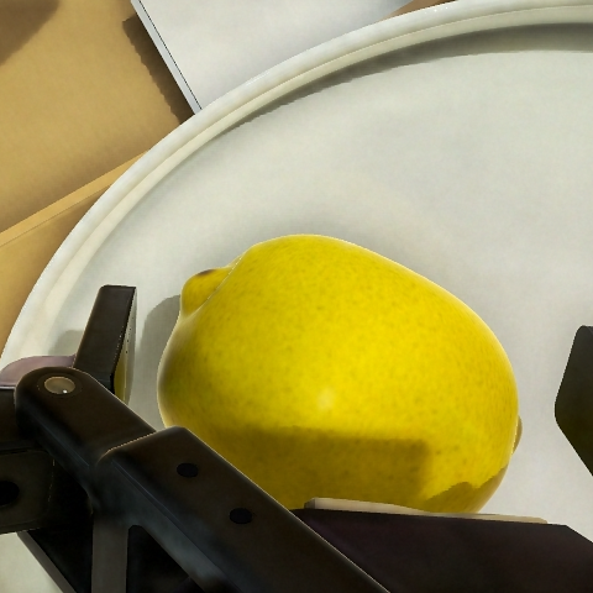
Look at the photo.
Estimate how far the spot at pixel (192,47) sits to the left or right of the gripper tips.
About 0.034 metres left.
The spot at pixel (539,257) - right of the hand or not? Return a boolean.
True
How far do the arm's fingertips sit from the spot at pixel (261,8)?
About 0.079 metres straight-line.
Determine the vertical component, in the gripper camera image, of the spot at pixel (539,257)'s offset from the gripper's pointing line.
Shift 0.008 metres up to line up.
State the up/down offset of the spot at pixel (192,47) from the gripper's pointing line in the end effector's frame.
About 0.050 metres up.
